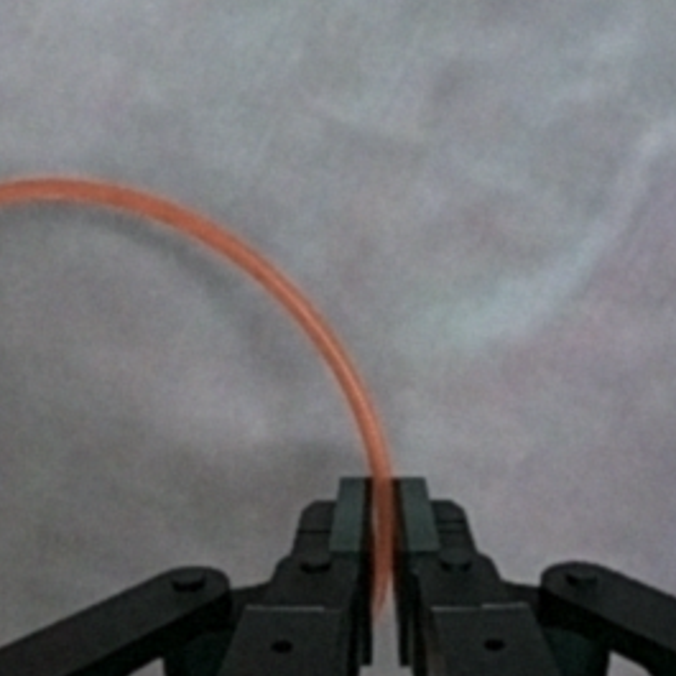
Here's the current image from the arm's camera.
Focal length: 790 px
- From the camera's point of view, is the orange ring seen at [264, 269] or the spot at [281, 669] farther away?
- the orange ring seen at [264, 269]
- From the camera, how far is the spot at [389, 483]?
- 15.4 cm
- How far from the spot at [654, 659] is the orange ring seen at [264, 269]?
- 9.5 cm
- Straight-line distance, the spot at [281, 669] to the spot at [605, 590]?
- 4.9 cm
- If I'm looking through this camera, how far away is the spot at [406, 544]?
- 12.2 cm
- Quick one: the spot at [667, 656] or the spot at [401, 491], which is farther out from the camera?
- the spot at [401, 491]
- Is the spot at [605, 590] at less than 20 cm from the camera? Write 1 for yes and 0 for no.
- 1
